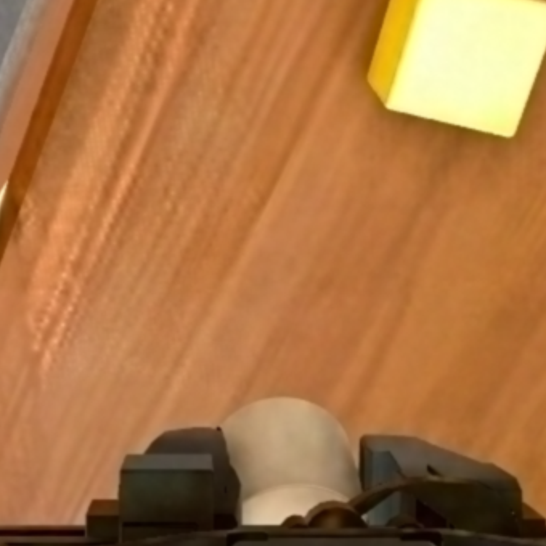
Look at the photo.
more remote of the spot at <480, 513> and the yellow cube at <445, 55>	the yellow cube at <445, 55>
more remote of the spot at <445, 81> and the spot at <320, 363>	the spot at <320, 363>
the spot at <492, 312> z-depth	27 cm
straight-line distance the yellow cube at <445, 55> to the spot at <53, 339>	13 cm
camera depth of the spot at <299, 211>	26 cm
